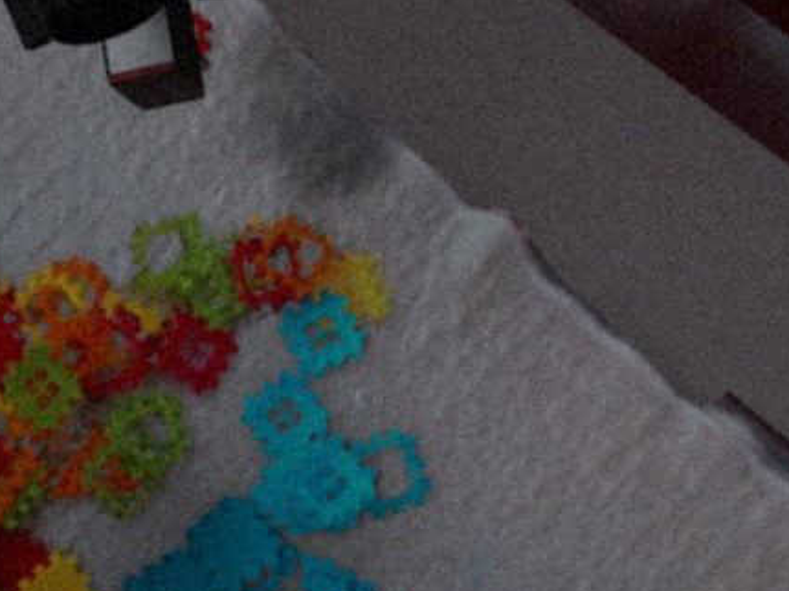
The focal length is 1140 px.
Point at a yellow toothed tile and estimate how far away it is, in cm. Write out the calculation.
Pixel: (61, 580)
Endpoints: (16, 584), (86, 584)
Size in the image = 86 - 16 = 70 px
Real size ~ 4.9 cm
Depth = focal length * real size / size in the image = 1140 * 4.9 / 70 = 79.8 cm
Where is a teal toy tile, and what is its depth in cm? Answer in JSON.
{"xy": [327, 566], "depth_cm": 79.6}
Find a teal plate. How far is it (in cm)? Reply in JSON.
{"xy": [263, 498], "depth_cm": 81.0}
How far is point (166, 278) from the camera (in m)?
0.847
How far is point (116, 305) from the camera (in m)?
0.847
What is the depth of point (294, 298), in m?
0.834
